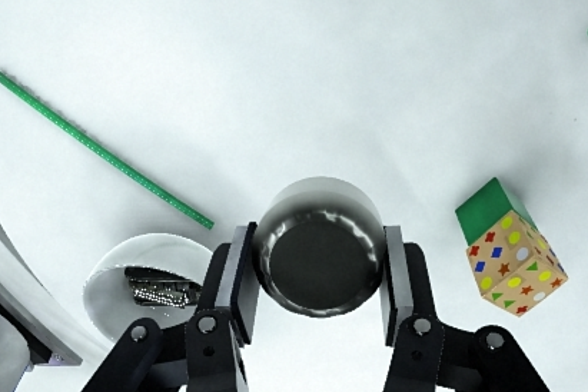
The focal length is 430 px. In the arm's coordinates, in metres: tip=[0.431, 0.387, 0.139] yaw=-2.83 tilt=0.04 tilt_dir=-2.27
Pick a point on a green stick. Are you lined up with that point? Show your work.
Green stick: at (23, 96)
Spot straight below the gripper: (321, 64)
Offset right in the picture ≈ -0.256 m
Offset up in the picture ≈ -0.003 m
Picture right, in the arm's axes = (cos(yaw), sin(yaw)) = (cos(-2.83), sin(-2.83)) = (-0.952, -0.307)
Picture up, in the arm's axes = (-sin(yaw), cos(yaw)) = (0.307, -0.952)
Move = offset right × picture right + offset up × picture up = -0.256 × (-0.952, -0.307) + (-0.003) × (0.307, -0.952) = (0.243, 0.081) m
Goal = tip + move = (0.431, 0.387) + (0.243, 0.081) = (0.674, 0.468) m
Length of the move = √(0.243² + 0.081²) = 0.256 m
Lined up (within 0.02 m)? 0.256 ≥ 0.02, so no
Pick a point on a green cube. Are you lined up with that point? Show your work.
Green cube: at (484, 208)
Spot straight below the gripper: (321, 64)
Offset right in the picture ≈ 0.136 m
Offset up in the picture ≈ -0.117 m
Picture right, in the arm's axes = (cos(yaw), sin(yaw)) = (cos(-2.83), sin(-2.83)) = (-0.952, -0.307)
Picture up, in the arm's axes = (-sin(yaw), cos(yaw)) = (0.307, -0.952)
Move = offset right × picture right + offset up × picture up = 0.136 × (-0.952, -0.307) + (-0.117) × (0.307, -0.952) = (-0.165, 0.070) m
Goal = tip + move = (0.431, 0.387) + (-0.165, 0.070) = (0.266, 0.457) m
Length of the move = √((-0.165)² + 0.070²) = 0.179 m
Lined up (within 0.02 m)? 0.179 ≥ 0.02, so no
